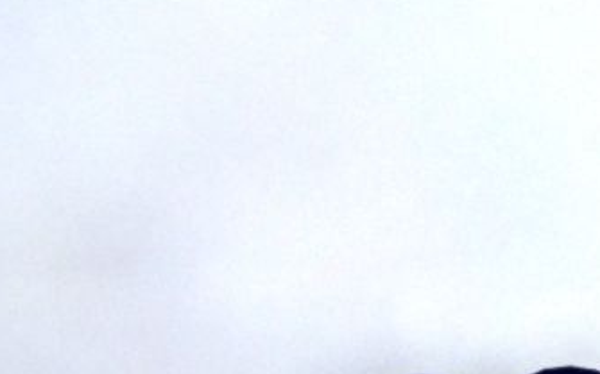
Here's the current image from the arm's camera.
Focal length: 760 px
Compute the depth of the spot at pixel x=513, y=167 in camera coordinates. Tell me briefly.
Approximately 104 millimetres.

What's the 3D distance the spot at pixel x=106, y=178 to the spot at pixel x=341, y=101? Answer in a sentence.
That's roughly 34 millimetres.

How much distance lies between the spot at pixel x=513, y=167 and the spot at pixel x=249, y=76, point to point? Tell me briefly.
Approximately 39 millimetres.

